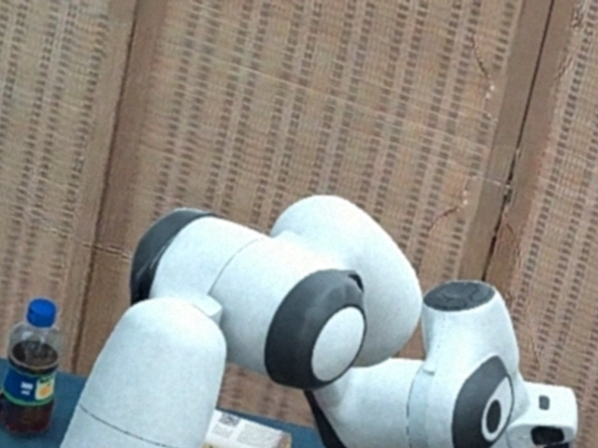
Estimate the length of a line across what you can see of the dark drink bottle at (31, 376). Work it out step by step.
Real size ≈ 5.1 cm
Edge pixels: (7, 372), (54, 380)
Size in the image = sqrt((54 - 7)^2 + (380 - 372)^2) = 48 px
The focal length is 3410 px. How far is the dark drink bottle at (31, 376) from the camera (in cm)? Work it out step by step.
Depth = focal length * real size / size in the image = 3410 * 5.1 / 48 = 362.3 cm
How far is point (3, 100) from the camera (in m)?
4.314
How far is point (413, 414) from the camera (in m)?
3.193
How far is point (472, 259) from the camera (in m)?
4.211
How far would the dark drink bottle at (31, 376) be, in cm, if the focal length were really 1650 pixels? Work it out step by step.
Depth = focal length * real size / size in the image = 1650 * 5.1 / 48 = 175.3 cm
